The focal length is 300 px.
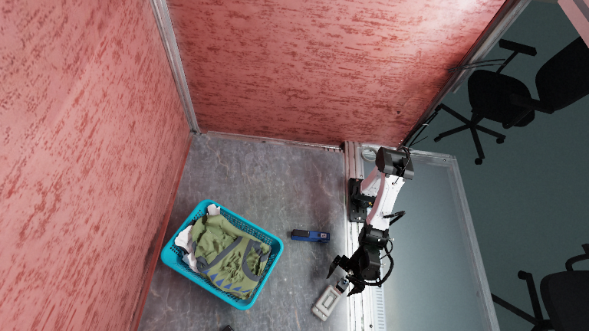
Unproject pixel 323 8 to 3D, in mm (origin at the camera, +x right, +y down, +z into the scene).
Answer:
(86, -468, 890)

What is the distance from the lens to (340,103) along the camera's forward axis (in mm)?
1233

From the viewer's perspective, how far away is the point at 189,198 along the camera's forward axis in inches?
47.74

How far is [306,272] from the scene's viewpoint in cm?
112.3

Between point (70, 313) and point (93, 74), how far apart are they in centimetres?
51.2

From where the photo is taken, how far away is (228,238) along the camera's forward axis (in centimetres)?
108.7

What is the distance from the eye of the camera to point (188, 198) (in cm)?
121.4

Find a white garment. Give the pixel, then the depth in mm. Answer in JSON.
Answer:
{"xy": [188, 253], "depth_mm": 1051}

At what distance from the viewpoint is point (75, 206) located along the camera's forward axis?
60.6 centimetres

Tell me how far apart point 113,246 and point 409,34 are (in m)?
1.066

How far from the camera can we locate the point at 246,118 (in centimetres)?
135.4

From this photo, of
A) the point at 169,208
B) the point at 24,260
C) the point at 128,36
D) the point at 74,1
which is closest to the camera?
the point at 24,260

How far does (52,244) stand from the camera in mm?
553

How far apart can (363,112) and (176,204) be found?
85.9cm

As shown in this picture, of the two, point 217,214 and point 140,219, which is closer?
point 140,219

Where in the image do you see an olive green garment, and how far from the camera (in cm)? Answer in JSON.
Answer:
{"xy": [231, 270], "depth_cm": 100.1}

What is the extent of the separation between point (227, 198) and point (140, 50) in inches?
24.68

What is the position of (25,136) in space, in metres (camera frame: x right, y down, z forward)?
(-0.417, -0.045, 0.463)

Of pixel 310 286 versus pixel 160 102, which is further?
pixel 310 286
